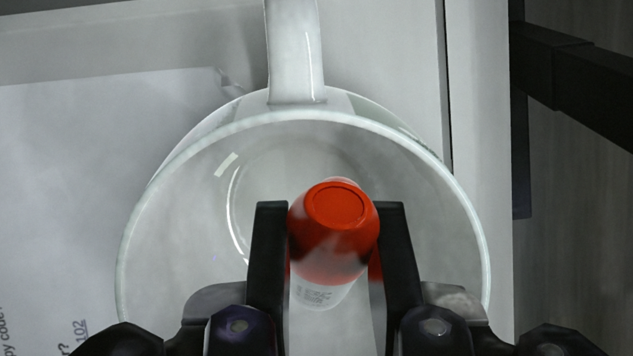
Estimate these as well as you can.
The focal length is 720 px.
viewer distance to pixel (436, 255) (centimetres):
28.2
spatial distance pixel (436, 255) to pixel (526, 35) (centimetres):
80.1
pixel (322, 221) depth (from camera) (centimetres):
13.4
